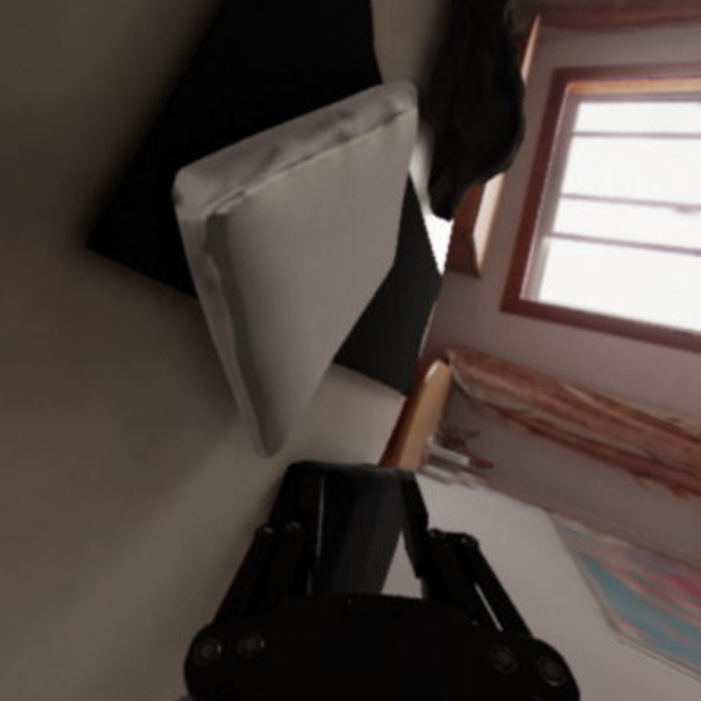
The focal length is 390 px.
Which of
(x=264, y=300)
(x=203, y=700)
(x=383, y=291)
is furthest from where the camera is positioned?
(x=383, y=291)

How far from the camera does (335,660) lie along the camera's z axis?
4.25 inches

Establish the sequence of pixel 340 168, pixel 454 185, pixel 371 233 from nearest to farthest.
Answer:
pixel 340 168, pixel 371 233, pixel 454 185

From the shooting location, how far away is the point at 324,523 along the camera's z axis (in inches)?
12.09

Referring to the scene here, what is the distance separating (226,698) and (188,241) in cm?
13.4

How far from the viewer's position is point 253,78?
16.4 centimetres

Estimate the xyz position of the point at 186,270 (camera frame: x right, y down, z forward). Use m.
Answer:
(-0.074, -0.040, 0.166)

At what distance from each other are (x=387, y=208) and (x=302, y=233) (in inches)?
5.13

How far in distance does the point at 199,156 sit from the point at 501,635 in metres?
0.19

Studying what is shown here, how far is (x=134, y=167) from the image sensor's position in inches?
5.02

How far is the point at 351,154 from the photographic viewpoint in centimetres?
22.5

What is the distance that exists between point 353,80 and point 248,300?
18.9 cm

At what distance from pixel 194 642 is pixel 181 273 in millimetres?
124

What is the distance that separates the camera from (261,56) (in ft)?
0.54

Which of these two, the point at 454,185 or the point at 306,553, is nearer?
the point at 306,553

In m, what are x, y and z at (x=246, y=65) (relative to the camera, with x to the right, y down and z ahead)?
(-0.049, -0.136, 0.158)

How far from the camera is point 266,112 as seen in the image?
0.18 metres

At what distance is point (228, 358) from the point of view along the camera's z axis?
0.19m

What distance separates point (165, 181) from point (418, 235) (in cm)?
40.6

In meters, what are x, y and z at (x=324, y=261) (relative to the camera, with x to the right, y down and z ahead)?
(-0.017, -0.061, 0.232)

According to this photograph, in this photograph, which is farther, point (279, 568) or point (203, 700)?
point (279, 568)

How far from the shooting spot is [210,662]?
105 mm
